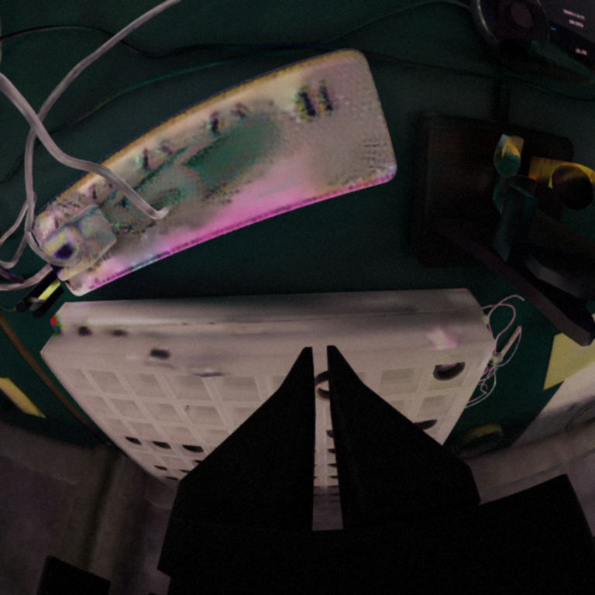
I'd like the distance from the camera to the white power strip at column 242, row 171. Roughly 138 mm
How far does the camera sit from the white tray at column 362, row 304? Roughly 204 mm
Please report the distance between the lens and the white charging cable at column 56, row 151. Roughly 76 mm
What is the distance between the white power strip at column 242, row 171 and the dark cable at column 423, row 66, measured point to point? Roughly 116 mm
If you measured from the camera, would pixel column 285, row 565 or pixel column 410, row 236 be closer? Pixel column 285, row 565
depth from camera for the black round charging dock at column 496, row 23 Roughly 91 mm
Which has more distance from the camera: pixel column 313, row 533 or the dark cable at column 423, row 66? The dark cable at column 423, row 66
